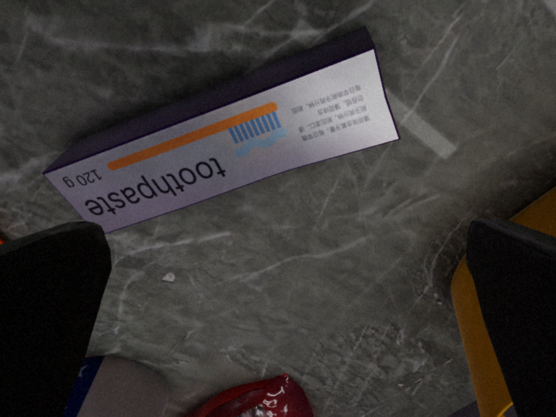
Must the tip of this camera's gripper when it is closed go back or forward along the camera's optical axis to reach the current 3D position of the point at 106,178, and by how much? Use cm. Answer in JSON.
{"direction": "forward", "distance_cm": 12.9}

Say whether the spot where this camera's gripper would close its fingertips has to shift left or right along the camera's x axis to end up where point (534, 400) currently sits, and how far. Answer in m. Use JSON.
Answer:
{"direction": "right", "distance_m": 0.040}

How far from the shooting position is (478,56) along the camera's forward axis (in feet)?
0.70

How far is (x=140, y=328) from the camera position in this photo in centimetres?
35.5

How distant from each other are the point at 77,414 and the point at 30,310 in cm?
32.7

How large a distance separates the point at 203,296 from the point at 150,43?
0.20 meters

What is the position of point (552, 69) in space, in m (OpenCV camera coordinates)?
(0.156, -0.080, 0.214)

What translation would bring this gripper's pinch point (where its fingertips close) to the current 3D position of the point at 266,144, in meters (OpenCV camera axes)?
(-0.010, -0.051, 0.115)

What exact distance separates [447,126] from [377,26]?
7.6cm

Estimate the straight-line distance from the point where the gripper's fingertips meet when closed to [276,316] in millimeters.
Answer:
261

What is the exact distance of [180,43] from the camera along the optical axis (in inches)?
8.57

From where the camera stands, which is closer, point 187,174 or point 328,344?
point 187,174

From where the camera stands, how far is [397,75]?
0.22 m

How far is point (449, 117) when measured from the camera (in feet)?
0.77

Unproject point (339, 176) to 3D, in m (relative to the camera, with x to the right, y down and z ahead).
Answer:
(0.041, -0.022, 0.260)

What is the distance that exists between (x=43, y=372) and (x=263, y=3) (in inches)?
7.61

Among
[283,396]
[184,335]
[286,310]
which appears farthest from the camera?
[283,396]

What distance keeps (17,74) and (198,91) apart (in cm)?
10.2

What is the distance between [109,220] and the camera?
0.24 m

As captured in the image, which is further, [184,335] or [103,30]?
[184,335]

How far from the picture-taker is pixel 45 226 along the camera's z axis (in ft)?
0.96

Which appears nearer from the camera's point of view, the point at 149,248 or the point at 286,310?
the point at 149,248

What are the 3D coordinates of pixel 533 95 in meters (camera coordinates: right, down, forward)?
(0.152, -0.067, 0.223)

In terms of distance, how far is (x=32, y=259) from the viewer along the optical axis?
2.64 inches

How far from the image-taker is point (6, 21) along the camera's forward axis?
0.22m

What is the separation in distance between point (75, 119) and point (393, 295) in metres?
0.26

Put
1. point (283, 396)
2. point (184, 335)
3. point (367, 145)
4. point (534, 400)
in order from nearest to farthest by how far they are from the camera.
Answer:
point (534, 400)
point (367, 145)
point (184, 335)
point (283, 396)
